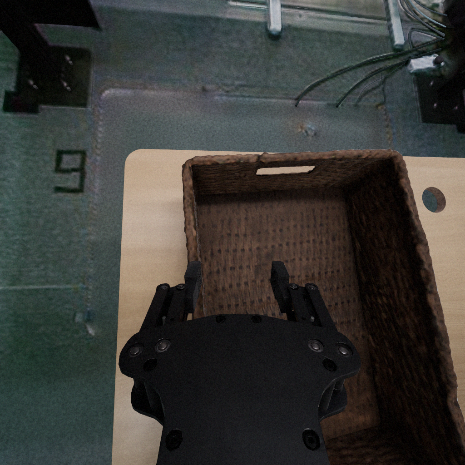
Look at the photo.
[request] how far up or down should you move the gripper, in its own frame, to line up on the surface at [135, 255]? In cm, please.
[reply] 6.9 centimeters down
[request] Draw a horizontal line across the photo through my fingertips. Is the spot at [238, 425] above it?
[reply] no
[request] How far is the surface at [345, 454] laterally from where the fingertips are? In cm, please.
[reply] 14.5 centimeters right
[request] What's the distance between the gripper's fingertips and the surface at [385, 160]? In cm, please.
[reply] roughly 24.9 centimeters
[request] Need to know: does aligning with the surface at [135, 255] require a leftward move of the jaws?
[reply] yes
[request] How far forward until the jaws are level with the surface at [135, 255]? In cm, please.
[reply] roughly 14.8 centimeters
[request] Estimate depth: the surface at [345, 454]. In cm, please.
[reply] roughly 27.2 centimeters
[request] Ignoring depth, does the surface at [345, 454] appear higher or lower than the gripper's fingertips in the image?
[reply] lower
